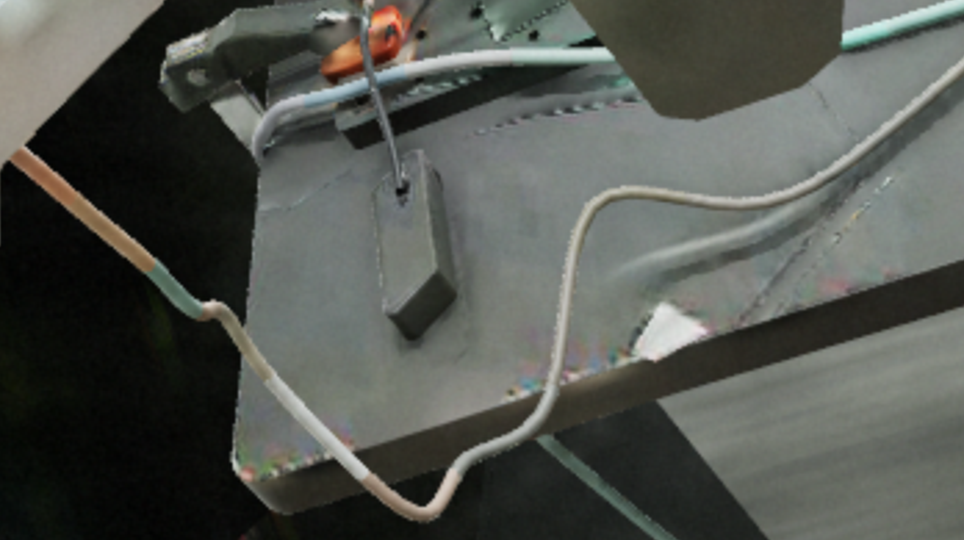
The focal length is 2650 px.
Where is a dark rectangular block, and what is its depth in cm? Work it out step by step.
Pixel: (414, 281)
Endpoints: (377, 249), (451, 240)
Size in pixels = √((451 - 377)² + (249 - 240)²) = 75 px
True size ≈ 2.8 cm
Depth = focal length · true size / size in pixels = 2650 · 2.8 / 75 = 98.9 cm
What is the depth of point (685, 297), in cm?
90.4
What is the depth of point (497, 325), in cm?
94.5
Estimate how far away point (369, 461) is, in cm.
94.5
